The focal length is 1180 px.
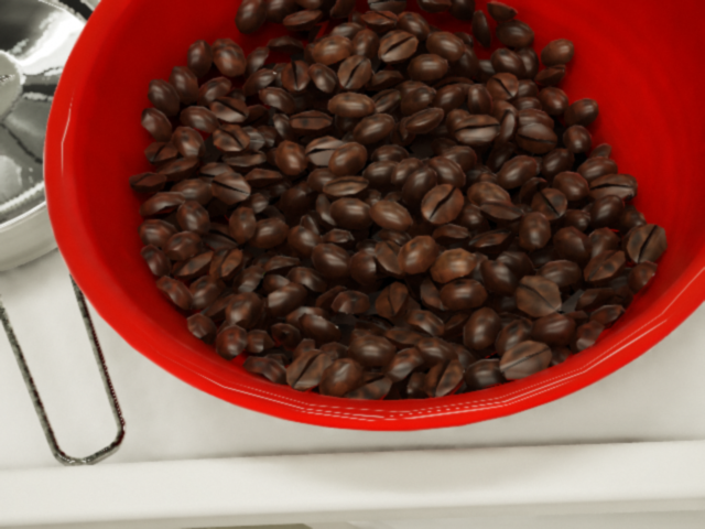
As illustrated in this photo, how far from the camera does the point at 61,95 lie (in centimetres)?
27.1

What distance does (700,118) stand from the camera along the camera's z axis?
269 mm

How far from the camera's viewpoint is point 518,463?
0.242 metres

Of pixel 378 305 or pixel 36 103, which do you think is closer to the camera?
pixel 378 305

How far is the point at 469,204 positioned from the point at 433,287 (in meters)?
0.025

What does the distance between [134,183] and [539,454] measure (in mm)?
114

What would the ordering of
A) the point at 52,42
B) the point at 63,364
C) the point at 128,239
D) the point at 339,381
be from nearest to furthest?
the point at 339,381, the point at 128,239, the point at 63,364, the point at 52,42

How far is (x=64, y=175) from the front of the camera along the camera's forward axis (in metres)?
0.260

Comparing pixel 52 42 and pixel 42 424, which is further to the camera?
pixel 52 42

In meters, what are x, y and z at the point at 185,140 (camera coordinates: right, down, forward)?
(-0.041, -0.031, 0.292)

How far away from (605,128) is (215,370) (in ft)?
0.428

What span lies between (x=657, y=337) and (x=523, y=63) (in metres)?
0.113

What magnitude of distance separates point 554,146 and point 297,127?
0.214 ft

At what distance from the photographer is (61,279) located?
1.028 ft

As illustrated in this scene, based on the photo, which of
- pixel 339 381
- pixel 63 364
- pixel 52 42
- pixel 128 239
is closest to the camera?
pixel 339 381

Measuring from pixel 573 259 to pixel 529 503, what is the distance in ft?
0.188

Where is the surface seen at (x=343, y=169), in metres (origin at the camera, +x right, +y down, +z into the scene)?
(-0.002, -0.023, 0.284)

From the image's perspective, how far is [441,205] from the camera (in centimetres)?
27.2

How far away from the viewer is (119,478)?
0.823 feet

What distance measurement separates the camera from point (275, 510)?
0.801 feet

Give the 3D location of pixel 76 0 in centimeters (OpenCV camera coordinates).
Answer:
(-7.8, -7.5, 33.2)

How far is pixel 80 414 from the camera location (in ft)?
0.953
